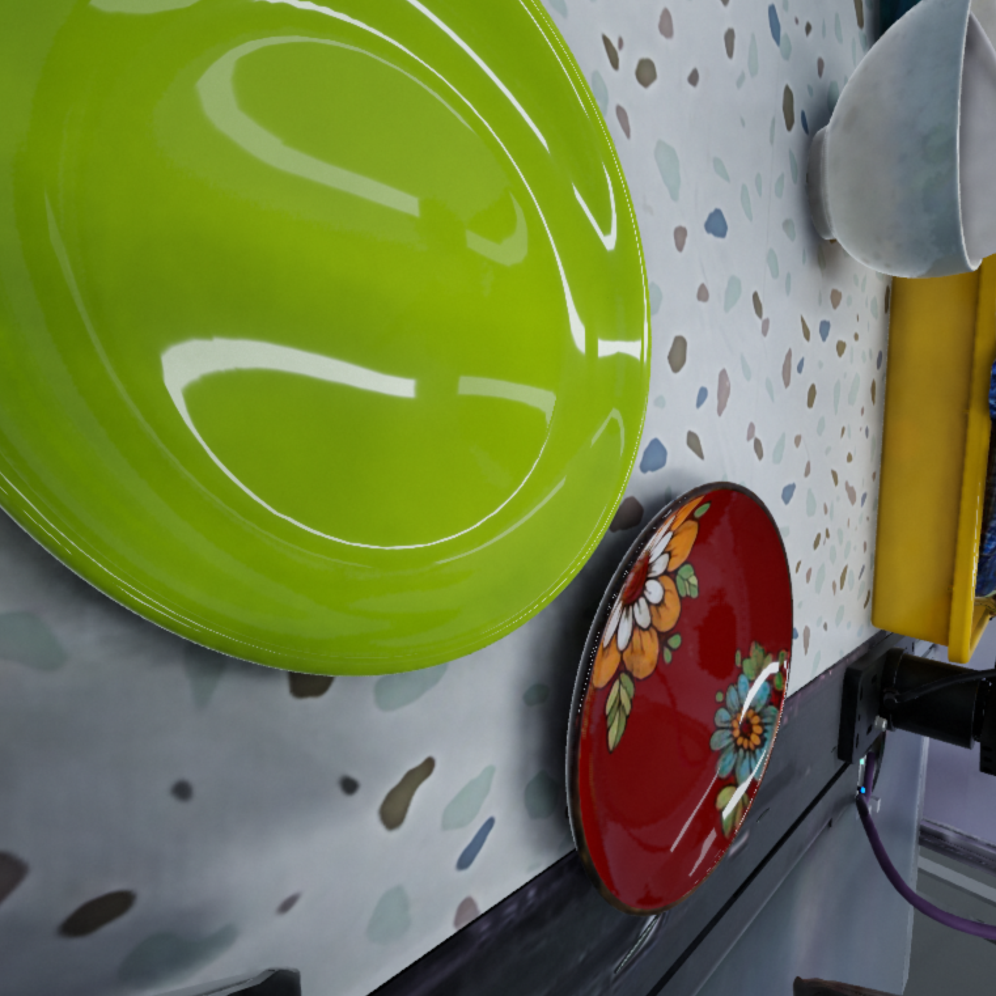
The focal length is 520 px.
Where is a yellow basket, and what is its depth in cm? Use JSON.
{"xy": [937, 602], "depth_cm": 39.1}
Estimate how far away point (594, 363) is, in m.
0.153
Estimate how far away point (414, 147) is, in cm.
11.3
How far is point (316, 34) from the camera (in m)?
0.097
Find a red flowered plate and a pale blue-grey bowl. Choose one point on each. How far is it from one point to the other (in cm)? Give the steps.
Red flowered plate: at (695, 691), depth ≈ 21.6 cm
Pale blue-grey bowl: at (910, 142), depth ≈ 21.3 cm
Offset in the image plane ≈ 24.2 cm
Depth offset = 21.6 - 21.3 = 0.3 cm
Distance = sqrt(offset in the image plane^2 + depth offset^2) = sqrt(24.2^2 + 0.3^2) = 24.2 cm
